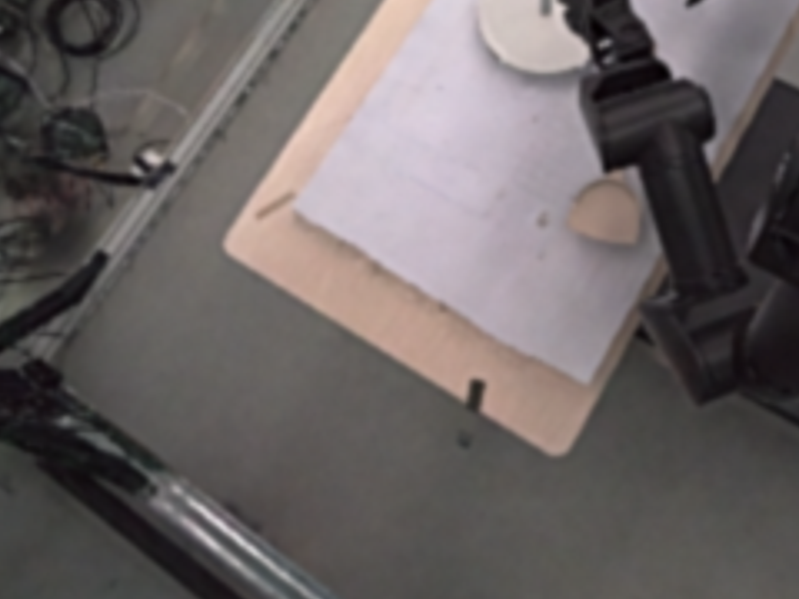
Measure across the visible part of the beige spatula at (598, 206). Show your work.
Real size ≈ 9.4 cm
Edges: (573, 206), (639, 206)
Size in the image = 639 − 573 = 66 px
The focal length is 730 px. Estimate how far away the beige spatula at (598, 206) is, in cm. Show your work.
Depth = focal length × real size ÷ size in the image = 730 × 9.4 ÷ 66 = 104.0 cm
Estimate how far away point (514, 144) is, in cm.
109.3
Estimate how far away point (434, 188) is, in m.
1.086
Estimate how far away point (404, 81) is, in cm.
113.1
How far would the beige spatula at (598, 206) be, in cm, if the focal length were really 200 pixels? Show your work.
Depth = focal length × real size ÷ size in the image = 200 × 9.4 ÷ 66 = 28.5 cm
